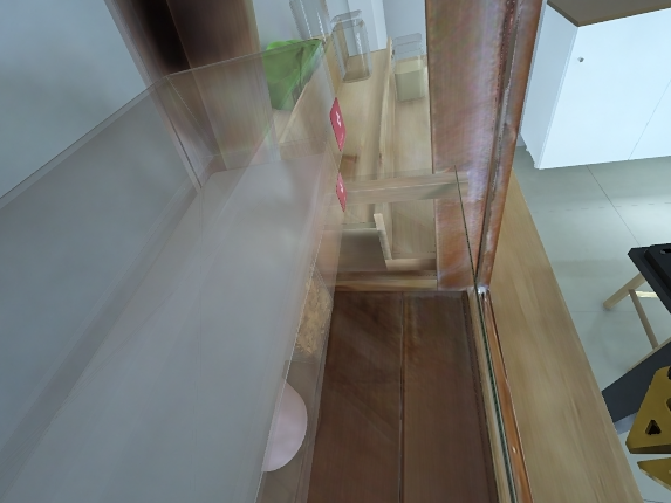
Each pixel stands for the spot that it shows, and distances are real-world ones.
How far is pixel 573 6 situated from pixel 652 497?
72.63 inches

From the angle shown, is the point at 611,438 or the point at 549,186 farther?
the point at 549,186

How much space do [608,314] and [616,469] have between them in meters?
1.309

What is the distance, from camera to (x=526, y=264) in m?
0.366

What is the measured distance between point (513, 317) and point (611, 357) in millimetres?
1188

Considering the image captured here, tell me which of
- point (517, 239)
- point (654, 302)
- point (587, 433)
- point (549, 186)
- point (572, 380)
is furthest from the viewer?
point (549, 186)

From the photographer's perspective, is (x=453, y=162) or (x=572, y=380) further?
(x=572, y=380)

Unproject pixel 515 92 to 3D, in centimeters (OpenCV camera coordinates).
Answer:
(11.0, -9.9, 16.5)

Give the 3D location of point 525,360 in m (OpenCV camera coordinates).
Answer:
(0.197, 0.109, 0.306)

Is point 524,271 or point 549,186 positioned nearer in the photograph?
point 524,271

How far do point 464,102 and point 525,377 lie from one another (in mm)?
274

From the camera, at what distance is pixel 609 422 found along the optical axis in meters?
0.260

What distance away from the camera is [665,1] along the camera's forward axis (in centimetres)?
97.8

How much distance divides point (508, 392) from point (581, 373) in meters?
0.082

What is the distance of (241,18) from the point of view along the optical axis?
0.524 feet

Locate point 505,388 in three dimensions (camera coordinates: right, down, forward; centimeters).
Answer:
(15.8, 12.4, 27.7)

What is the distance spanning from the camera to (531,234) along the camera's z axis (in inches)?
15.31

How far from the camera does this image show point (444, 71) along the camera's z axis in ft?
0.535

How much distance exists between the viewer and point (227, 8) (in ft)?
0.516

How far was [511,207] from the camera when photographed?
16.71 inches

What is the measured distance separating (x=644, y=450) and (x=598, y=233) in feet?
5.740

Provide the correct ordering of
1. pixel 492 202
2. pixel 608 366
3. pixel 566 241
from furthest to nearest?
pixel 566 241 → pixel 608 366 → pixel 492 202

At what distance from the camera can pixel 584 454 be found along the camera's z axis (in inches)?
10.01
